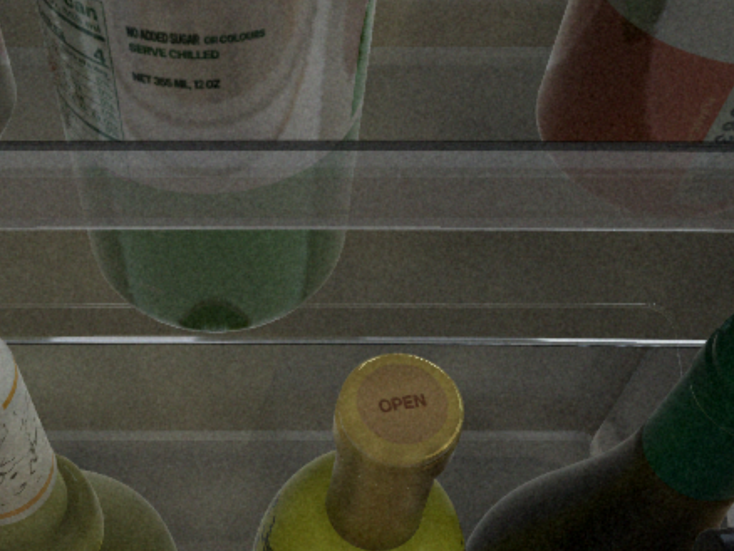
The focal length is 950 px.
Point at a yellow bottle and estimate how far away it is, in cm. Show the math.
Pixel: (339, 541)
Endpoints: (253, 545), (464, 545)
Apparent span = 464 - 253 = 211 px
Actual span: about 6.5 cm
Depth = focal length * actual span / apparent span = 950 * 6.5 / 211 = 29.3 cm
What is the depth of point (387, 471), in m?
0.22
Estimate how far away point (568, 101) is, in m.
0.24
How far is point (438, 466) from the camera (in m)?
0.22
